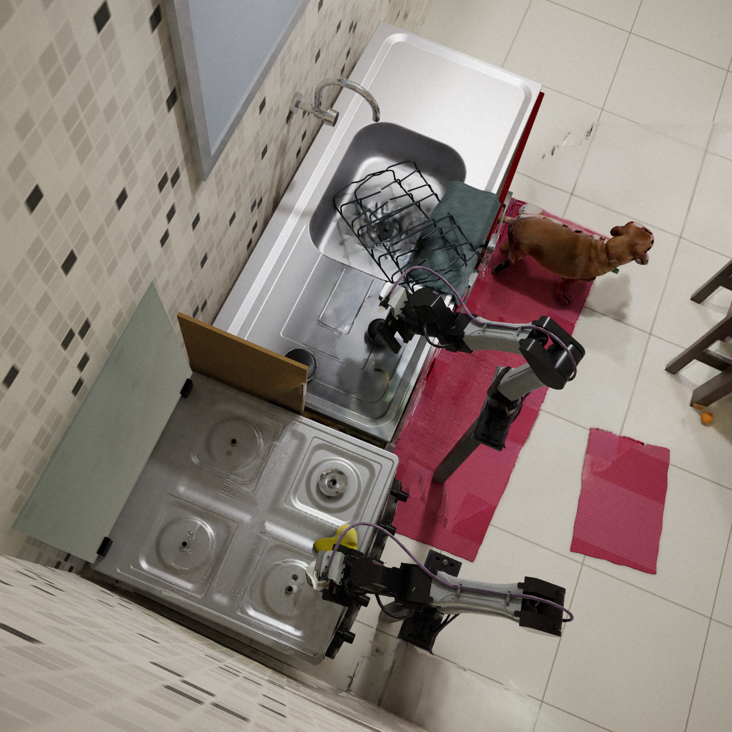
**what is distance of the surface at (17, 79) to the camera**
Roughly 0.84 metres.

**How much more distant from the viewpoint is the small pink mat at pixel (636, 512) than the black wire pan supports at pixel (412, 198)?**
0.57 metres farther.

**Work out how far the dark chair at pixel (700, 353) is from the camera's viewpoint.**
2.75 metres, roughly.

